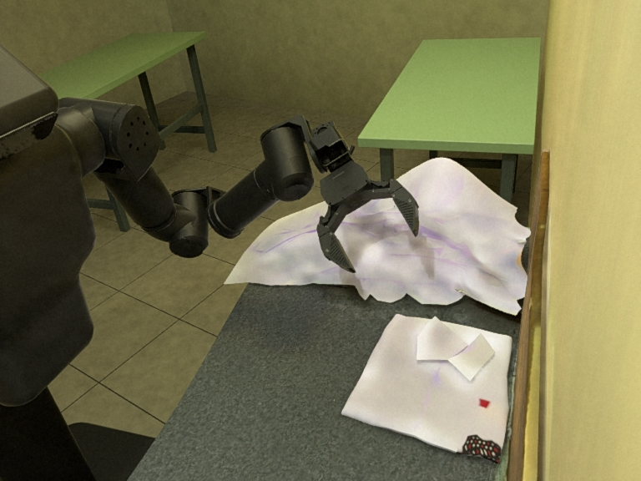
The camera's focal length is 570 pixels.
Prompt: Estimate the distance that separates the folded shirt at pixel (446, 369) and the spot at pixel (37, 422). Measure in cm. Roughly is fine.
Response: 73cm

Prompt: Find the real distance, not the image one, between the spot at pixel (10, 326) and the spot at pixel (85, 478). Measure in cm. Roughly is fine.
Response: 59cm

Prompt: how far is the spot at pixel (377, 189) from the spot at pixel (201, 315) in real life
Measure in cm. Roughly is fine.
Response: 160cm

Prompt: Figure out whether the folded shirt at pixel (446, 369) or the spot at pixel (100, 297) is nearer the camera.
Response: the folded shirt at pixel (446, 369)

